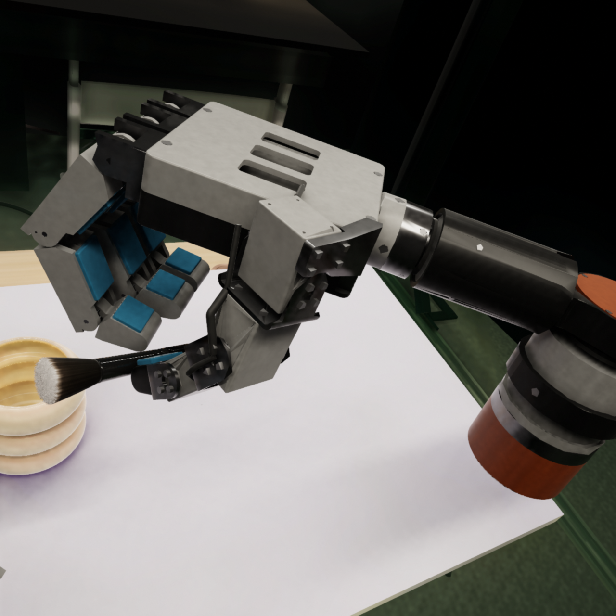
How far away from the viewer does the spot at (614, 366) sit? 29.2 cm
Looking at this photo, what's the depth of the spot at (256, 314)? 23.3 cm
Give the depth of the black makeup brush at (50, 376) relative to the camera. 27.2 cm
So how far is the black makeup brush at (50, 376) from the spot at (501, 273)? 23.6 cm
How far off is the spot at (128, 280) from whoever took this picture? 33.8 cm
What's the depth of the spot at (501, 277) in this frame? 28.2 cm
